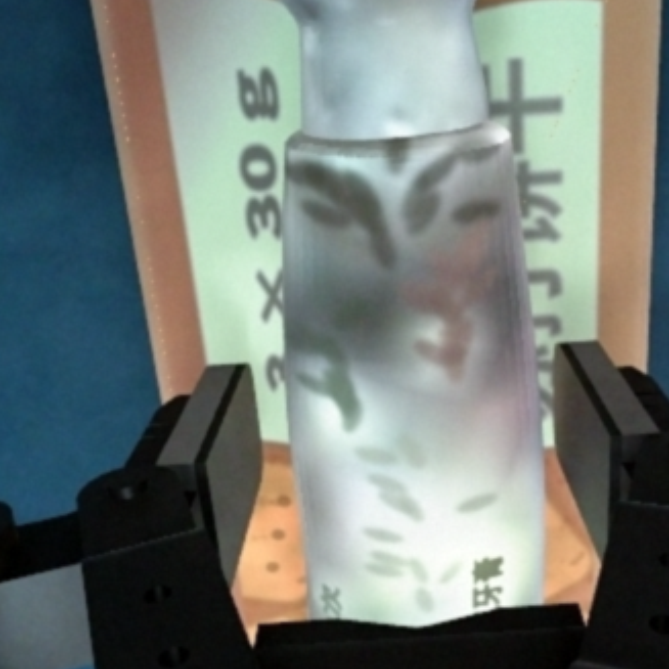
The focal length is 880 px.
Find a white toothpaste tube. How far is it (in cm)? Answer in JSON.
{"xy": [397, 391], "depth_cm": 13.1}
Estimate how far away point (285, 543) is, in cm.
17.0
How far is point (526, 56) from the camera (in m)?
0.140
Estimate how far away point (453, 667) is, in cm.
7.6
